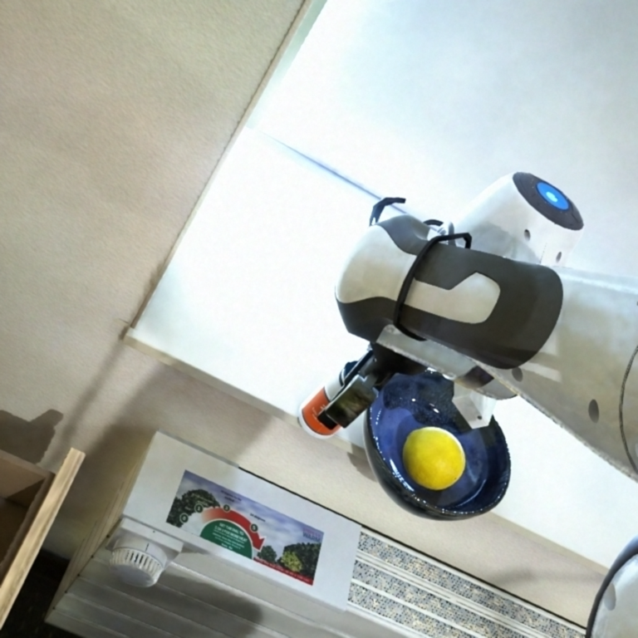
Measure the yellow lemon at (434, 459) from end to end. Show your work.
Physical size: about 7.0 cm
Edge pixels: (434, 426), (434, 489)
Apparent size = 489 - 426 = 63 px
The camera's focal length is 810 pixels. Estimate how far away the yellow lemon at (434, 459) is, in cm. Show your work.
Depth = focal length * physical size / apparent size = 810 * 7.0 / 63 = 90.0 cm
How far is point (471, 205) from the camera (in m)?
0.668
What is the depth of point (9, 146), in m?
0.743
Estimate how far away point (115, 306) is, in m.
0.874
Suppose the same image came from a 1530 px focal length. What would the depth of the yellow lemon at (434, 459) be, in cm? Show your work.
Depth = focal length * physical size / apparent size = 1530 * 7.0 / 63 = 170.0 cm
